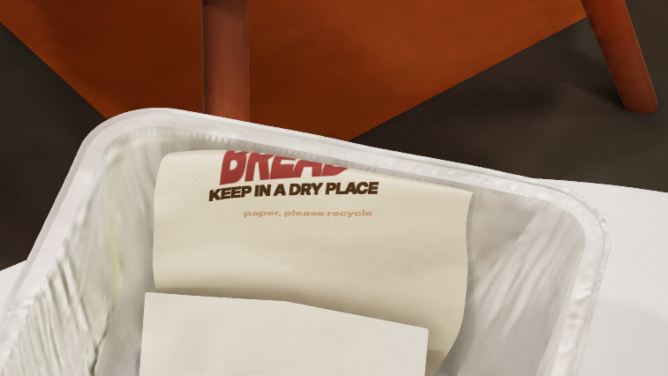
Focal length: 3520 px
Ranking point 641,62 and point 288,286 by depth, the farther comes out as point 641,62.
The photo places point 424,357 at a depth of 1.68 metres.
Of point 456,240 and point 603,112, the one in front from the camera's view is point 456,240.
